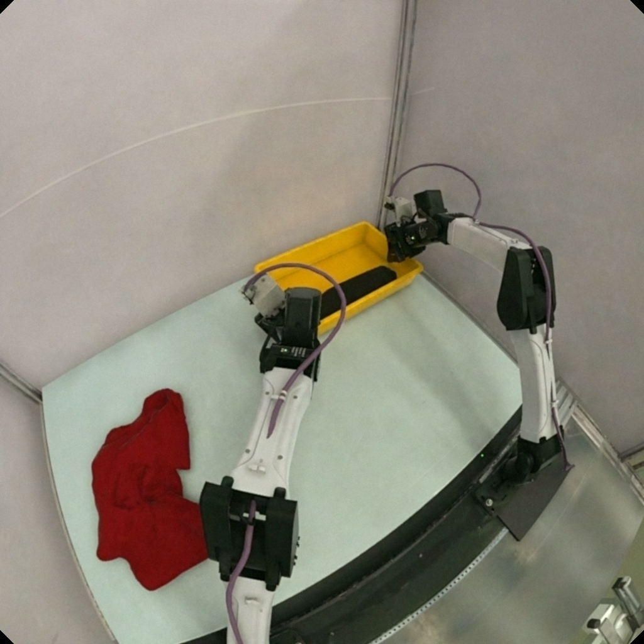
If I'm looking through this camera, how far away is the spot at 231,229 (m)? Answer: 0.688
Could you work out the distance between the spot at 288,87 and the spot at 371,276 (m)? Answer: 0.487
What is the distance between the camera and the spot at 421,37 (m)? Answer: 0.483
Please compute the straight-line distance between the spot at 231,229 and the spot at 465,395. Report lengths in m. Answer: 0.664
Which sits further from the lens, the spot at 465,395 or the spot at 371,276? Answer: spot at 371,276
please estimate depth for the spot at 364,454
Report lengths in m. Answer: 0.547
